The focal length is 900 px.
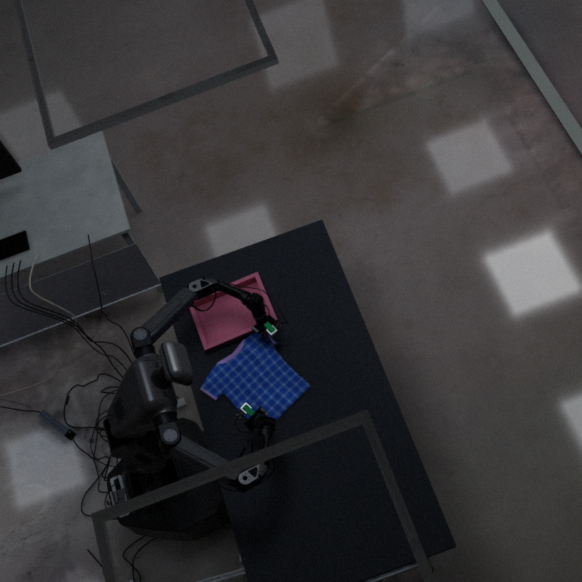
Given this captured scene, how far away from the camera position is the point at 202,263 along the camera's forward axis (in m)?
4.62

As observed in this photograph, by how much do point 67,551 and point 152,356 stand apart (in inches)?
69.01

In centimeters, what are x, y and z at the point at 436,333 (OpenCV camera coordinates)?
(84.7, 24.6, 522.3)

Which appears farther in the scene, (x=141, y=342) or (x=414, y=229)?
(x=414, y=229)

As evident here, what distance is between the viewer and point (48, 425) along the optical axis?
539.1 cm

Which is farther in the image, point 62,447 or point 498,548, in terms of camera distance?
point 62,447

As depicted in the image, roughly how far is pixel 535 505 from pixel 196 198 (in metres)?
2.88

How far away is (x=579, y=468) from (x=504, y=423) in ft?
1.45

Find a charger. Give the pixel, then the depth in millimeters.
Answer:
(58,427), 5268 millimeters

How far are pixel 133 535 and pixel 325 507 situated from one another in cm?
152.7

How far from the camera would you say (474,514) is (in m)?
4.71

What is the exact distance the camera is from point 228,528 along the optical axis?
4910mm

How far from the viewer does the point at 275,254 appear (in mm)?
4568

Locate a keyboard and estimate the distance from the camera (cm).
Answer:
(10,244), 503.8 cm

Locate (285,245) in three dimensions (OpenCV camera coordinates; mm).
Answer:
(-28, -230, 4582)

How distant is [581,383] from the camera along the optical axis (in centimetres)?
493.5

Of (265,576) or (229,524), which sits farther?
(229,524)

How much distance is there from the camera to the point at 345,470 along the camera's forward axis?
3.99 m

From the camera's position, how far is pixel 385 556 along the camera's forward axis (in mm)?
3789
